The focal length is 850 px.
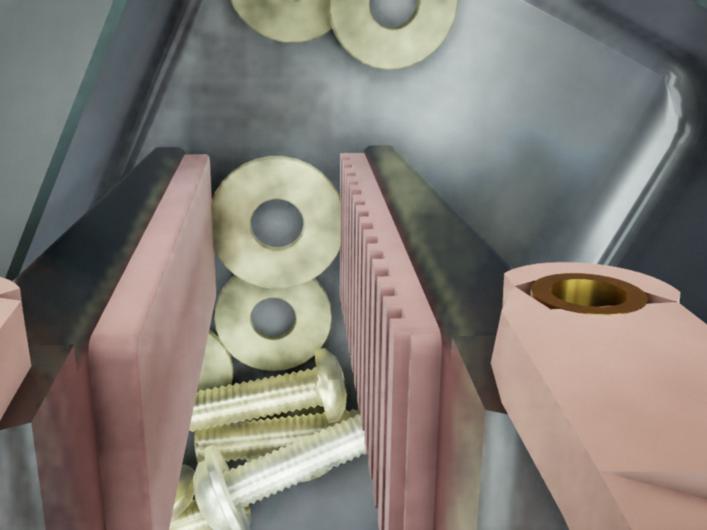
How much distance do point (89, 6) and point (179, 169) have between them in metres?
0.023

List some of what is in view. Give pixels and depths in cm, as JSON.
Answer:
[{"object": "metal bolt", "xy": [226, 503], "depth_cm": 11.6}, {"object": "gold washer", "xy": [241, 248], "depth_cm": 10.9}]

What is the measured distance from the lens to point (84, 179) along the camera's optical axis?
104 millimetres

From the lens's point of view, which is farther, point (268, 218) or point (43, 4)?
point (268, 218)

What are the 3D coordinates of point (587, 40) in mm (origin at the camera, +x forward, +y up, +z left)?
(118, 31, -32)

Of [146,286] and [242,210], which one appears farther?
[242,210]

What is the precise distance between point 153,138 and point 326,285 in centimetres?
3.3

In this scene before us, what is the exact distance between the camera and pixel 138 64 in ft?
0.342

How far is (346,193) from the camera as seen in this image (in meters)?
0.097

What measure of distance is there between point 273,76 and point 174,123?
1.5cm

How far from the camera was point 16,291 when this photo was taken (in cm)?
4.5

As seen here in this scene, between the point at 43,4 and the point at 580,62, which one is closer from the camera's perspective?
the point at 43,4

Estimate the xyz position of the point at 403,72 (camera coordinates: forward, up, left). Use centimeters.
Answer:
(11.8, 2.7, -0.7)

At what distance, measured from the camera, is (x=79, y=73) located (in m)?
0.081

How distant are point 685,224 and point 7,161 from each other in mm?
88

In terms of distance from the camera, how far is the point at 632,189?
0.126 metres

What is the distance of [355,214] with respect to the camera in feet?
0.274

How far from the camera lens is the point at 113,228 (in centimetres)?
7.2
